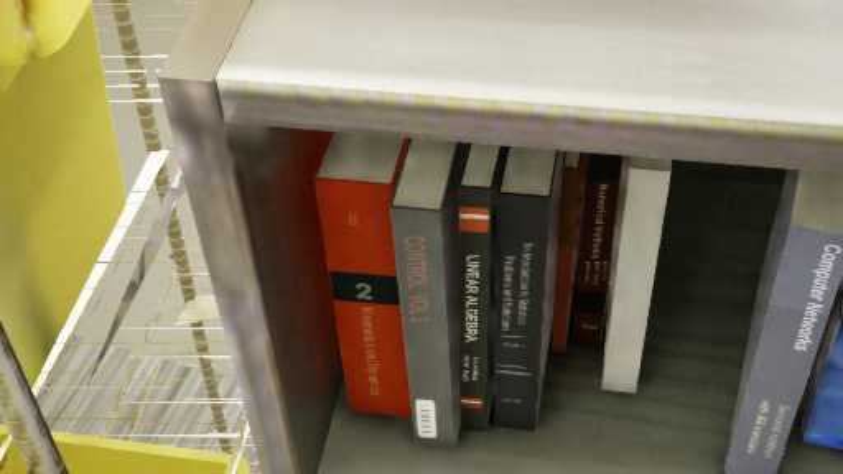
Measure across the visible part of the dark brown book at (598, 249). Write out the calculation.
Physical span ≈ 2.2 cm
Opposite edges: (579, 247), (612, 251)
Span in pixels = √((612 - 579)² + (251 - 247)²) = 33 px
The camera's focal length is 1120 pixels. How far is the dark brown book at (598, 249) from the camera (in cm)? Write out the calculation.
Depth = focal length · physical span / span in pixels = 1120 · 2.2 / 33 = 74.7 cm
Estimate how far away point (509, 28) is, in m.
0.52
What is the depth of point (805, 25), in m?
0.51
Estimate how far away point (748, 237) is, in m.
0.92
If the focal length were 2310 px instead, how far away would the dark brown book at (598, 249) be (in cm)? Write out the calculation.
Depth = focal length · physical span / span in pixels = 2310 · 2.2 / 33 = 154.0 cm
